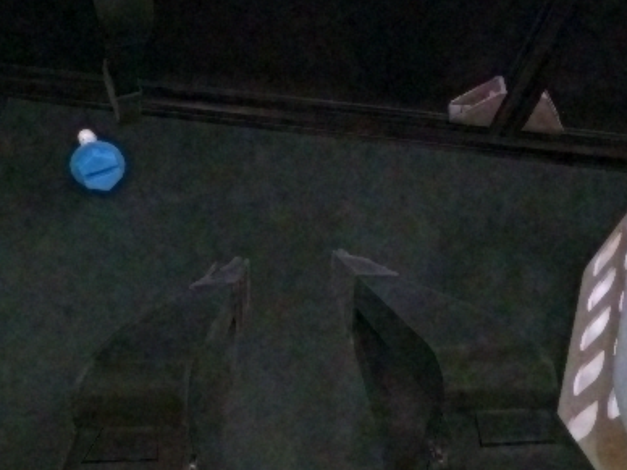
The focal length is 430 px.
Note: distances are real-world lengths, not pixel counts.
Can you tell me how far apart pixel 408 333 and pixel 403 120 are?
0.885ft

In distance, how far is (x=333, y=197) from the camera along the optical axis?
304mm

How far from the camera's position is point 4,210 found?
0.883 ft

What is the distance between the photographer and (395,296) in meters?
0.103

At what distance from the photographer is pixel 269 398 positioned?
8.46 inches

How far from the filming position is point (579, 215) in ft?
1.033

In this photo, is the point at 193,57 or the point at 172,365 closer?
the point at 172,365

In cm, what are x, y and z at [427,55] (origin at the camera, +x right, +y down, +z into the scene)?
(7.5, -12.2, 31.2)

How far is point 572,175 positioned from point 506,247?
0.316ft

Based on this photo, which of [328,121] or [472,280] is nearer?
[472,280]

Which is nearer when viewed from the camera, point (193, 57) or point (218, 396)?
point (218, 396)

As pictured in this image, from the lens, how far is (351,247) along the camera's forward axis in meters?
0.279

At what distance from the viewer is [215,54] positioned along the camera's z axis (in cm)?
32.2

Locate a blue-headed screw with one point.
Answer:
(104,163)

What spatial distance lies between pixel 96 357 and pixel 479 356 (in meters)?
0.067

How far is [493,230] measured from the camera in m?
0.299

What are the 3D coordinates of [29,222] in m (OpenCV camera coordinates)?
(-0.186, -0.008, 0.266)

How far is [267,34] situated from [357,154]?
106mm
